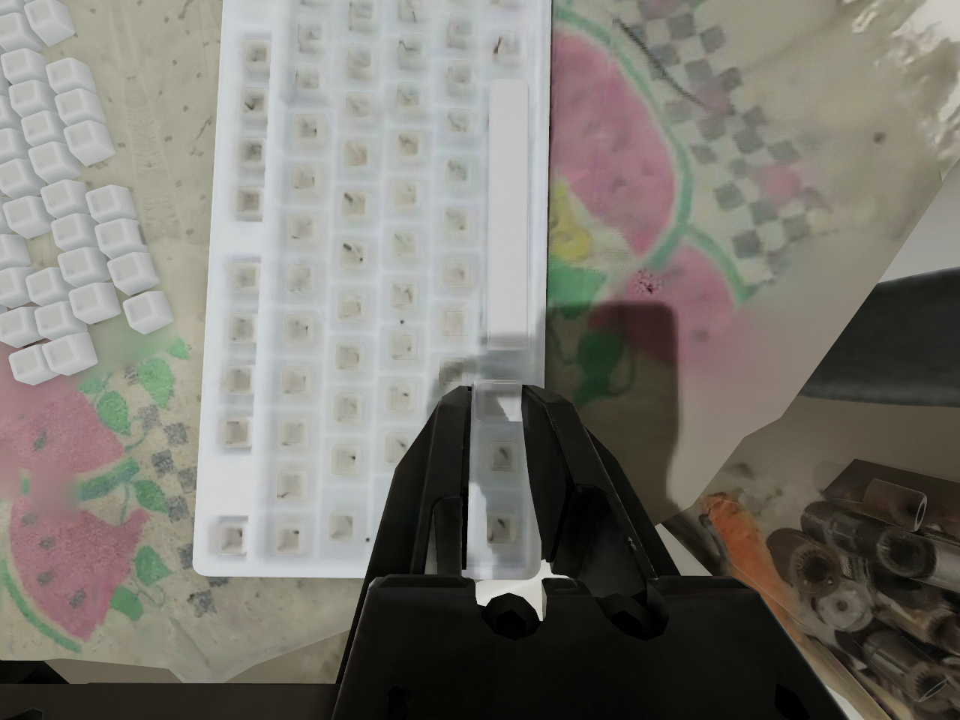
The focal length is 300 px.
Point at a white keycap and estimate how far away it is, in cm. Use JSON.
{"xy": [506, 391], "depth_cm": 10.3}
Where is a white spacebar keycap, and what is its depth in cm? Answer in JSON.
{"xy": [506, 328], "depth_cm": 11.5}
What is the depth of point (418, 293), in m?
0.118
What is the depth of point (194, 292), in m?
0.140
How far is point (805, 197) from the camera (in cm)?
12.1
